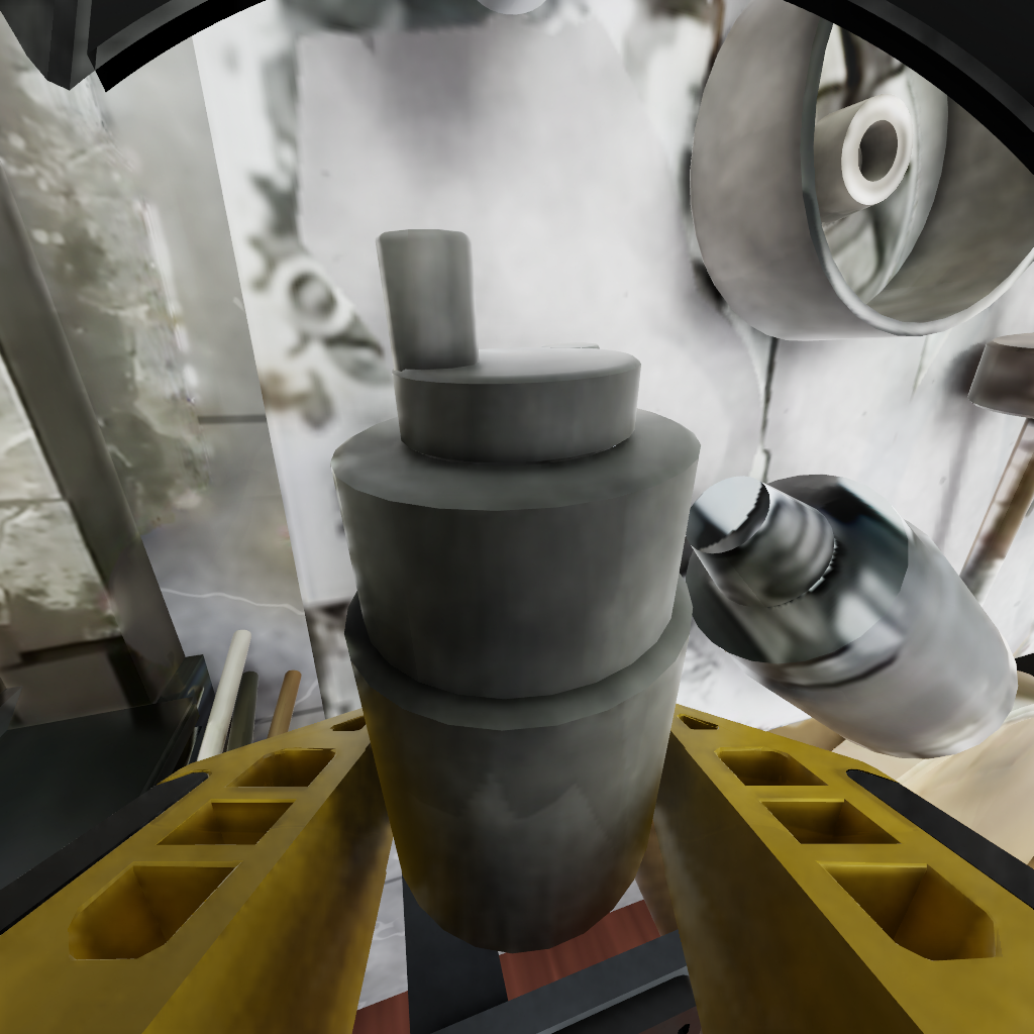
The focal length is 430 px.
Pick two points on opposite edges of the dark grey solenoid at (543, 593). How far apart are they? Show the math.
Physical size: about 4.4 cm
Opposite edges: (356, 585), (691, 601)
Apparent size = sqrt((691 - 356)^2 + (601 - 585)^2) = 335 px
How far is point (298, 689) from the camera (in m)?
0.596
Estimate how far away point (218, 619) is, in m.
0.552
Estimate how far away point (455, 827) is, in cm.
5.2
